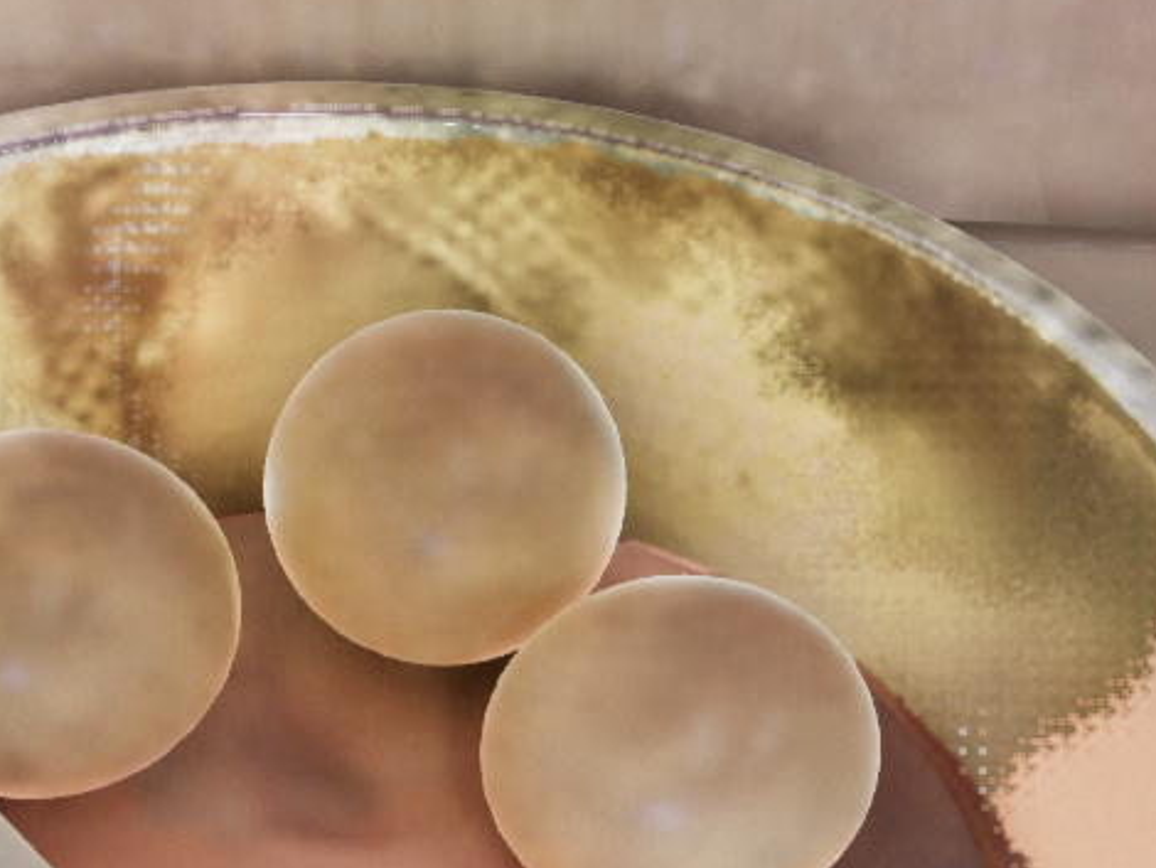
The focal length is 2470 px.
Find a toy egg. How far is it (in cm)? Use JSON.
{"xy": [475, 465], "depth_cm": 26.6}
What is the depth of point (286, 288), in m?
0.301
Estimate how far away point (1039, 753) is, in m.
0.279
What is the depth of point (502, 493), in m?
0.267
